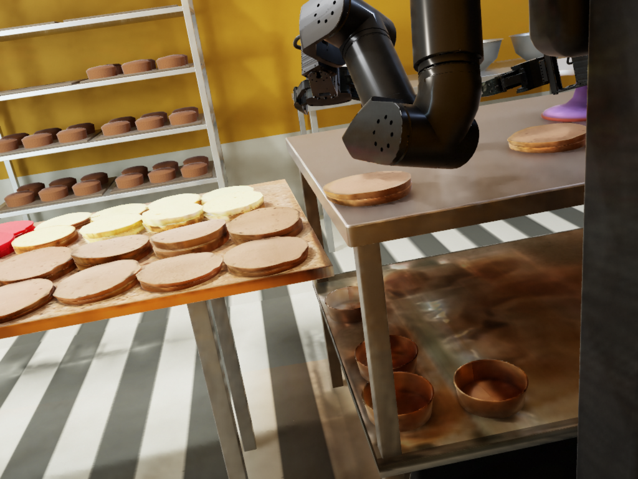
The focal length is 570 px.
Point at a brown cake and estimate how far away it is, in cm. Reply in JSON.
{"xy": [371, 186], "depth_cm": 103.9}
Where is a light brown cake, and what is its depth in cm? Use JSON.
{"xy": [261, 264], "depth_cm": 101.9}
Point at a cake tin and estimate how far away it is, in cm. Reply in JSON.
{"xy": [497, 395], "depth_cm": 123.4}
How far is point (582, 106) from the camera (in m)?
1.47
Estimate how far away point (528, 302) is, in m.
1.60
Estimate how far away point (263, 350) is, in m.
2.37
